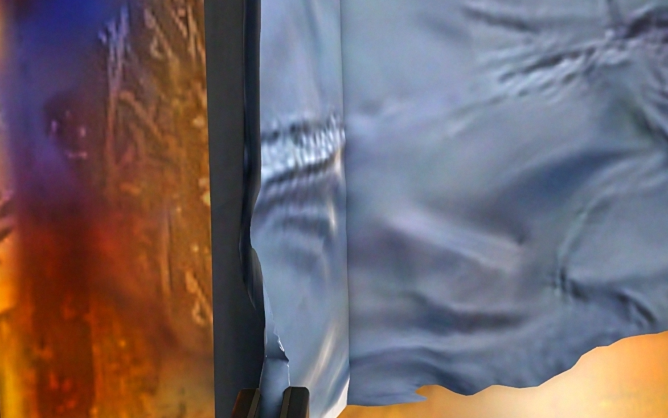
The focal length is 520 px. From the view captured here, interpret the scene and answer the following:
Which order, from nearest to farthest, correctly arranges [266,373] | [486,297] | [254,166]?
[266,373]
[254,166]
[486,297]

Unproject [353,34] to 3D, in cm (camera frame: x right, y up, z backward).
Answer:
(1.5, 13.6, -40.3)

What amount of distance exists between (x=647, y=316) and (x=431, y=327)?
0.554 feet

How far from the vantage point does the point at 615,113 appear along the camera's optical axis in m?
0.409

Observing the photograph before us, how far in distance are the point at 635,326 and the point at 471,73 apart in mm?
234

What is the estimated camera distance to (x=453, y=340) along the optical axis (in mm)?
392

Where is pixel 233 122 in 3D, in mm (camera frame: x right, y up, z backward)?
(-35, 30, -178)

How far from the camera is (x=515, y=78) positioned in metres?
0.407

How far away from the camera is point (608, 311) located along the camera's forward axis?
15.72 inches

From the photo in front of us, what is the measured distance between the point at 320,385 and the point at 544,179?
0.229 m

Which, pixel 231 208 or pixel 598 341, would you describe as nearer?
pixel 231 208

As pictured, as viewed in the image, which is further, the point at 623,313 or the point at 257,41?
the point at 623,313

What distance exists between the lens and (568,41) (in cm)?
41.1

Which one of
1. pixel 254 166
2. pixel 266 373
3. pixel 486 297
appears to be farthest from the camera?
pixel 486 297

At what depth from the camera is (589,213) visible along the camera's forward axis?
0.403 m

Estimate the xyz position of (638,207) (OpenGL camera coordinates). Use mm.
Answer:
(237, 1, -404)

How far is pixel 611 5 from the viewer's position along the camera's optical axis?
415 millimetres

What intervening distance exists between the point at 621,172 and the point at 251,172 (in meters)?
0.334

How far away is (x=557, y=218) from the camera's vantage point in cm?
40.2

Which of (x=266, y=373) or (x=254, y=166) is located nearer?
(x=266, y=373)

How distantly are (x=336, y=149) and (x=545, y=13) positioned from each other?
203mm

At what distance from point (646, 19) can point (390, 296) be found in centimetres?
30.2

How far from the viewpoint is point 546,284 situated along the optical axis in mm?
398
